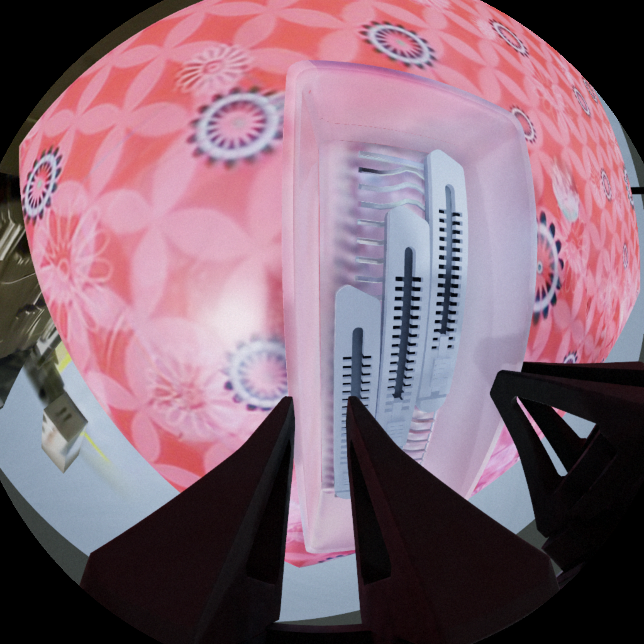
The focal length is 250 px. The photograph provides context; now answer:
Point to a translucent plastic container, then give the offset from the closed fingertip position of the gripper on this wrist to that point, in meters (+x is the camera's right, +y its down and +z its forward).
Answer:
(308,130), offset (-0.005, -0.116, 0.001)

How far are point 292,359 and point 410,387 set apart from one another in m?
0.08

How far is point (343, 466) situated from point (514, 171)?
7.78 inches

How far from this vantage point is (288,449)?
7.2 cm

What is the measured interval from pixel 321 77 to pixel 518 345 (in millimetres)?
153

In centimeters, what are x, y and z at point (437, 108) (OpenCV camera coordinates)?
(5.5, -10.2, 7.7)

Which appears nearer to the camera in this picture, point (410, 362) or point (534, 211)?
point (534, 211)

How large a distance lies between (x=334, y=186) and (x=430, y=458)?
0.20 meters

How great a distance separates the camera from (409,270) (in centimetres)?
12.0

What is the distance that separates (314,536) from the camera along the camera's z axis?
131 mm

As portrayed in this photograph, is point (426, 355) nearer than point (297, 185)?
No

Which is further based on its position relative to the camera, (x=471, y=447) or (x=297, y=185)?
(x=471, y=447)

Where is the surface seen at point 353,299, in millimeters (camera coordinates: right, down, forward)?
(15, -11, 116)

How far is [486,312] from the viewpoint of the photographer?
0.12 m

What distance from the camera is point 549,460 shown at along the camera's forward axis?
0.06 meters

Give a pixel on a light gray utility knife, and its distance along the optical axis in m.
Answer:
(444, 302), 0.125 m

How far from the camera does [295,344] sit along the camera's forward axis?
3.38 inches

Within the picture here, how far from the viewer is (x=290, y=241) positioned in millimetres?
77

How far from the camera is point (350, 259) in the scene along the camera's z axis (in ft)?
0.42
